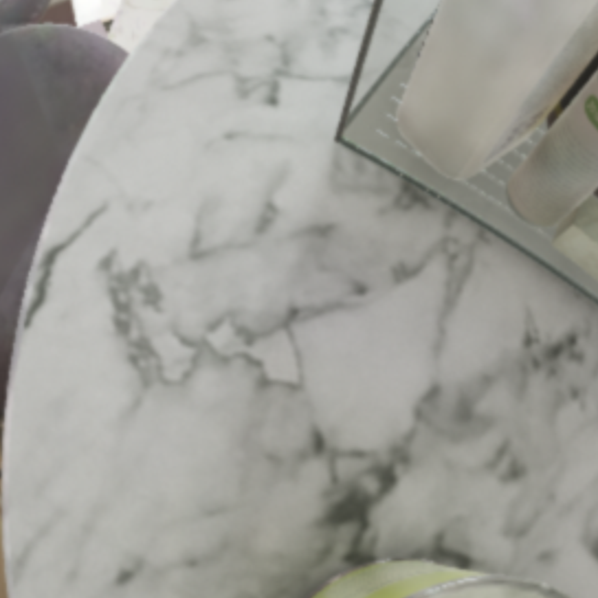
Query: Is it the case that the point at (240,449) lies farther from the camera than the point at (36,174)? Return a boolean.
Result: false
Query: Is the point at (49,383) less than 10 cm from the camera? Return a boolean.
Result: false
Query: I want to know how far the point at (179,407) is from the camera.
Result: Looks like 16.8 cm.
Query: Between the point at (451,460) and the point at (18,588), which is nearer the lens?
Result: That's the point at (18,588).
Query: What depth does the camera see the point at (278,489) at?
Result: It's 16.3 cm away.
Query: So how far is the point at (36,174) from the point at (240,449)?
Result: Estimated: 48.7 cm.
